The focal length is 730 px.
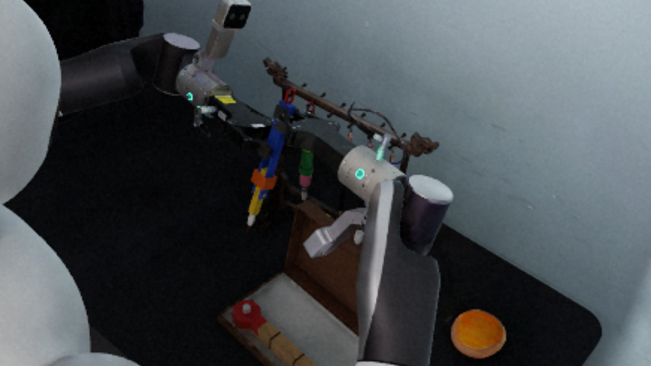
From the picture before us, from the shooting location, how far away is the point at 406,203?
85.2 cm

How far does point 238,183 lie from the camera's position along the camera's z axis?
1.583 m

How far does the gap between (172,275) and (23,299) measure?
2.245 feet

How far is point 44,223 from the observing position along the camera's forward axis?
1460 mm

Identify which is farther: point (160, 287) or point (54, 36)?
point (54, 36)

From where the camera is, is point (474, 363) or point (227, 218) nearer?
point (474, 363)

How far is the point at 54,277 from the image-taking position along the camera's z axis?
74.3 cm

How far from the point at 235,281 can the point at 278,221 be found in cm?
17.8

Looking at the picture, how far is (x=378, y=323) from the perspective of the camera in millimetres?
787

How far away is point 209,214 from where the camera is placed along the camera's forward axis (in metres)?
1.509

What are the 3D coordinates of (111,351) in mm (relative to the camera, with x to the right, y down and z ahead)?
(-377, 298, 1298)

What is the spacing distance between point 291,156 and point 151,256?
408 millimetres

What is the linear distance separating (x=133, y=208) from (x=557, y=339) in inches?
34.40

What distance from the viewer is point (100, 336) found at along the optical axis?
129.2 cm

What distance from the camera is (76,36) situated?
1.822 metres

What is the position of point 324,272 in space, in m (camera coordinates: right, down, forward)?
(-0.001, 0.166, 1.350)

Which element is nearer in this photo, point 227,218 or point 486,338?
point 486,338
